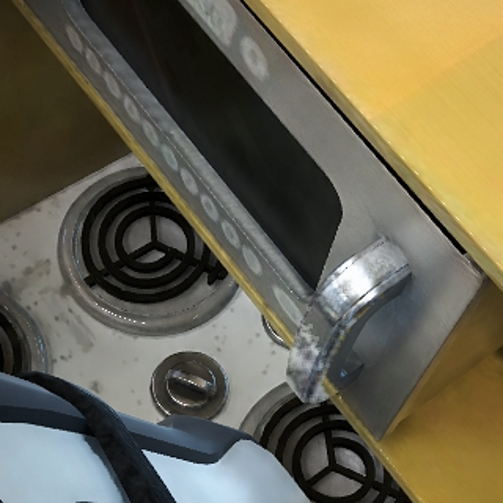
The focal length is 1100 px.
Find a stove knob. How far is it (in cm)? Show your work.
Position in the image: (192, 378)
Opposite edges: (172, 367), (208, 404)
Size in pixels = sqrt((208 - 172)**2 + (404 - 367)**2) = 52 px
True size ~ 3.5 cm
Depth = focal length * true size / size in pixels = 1100 * 3.5 / 52 = 74.0 cm
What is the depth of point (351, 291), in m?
0.377
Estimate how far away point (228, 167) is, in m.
0.491
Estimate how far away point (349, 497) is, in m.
0.710
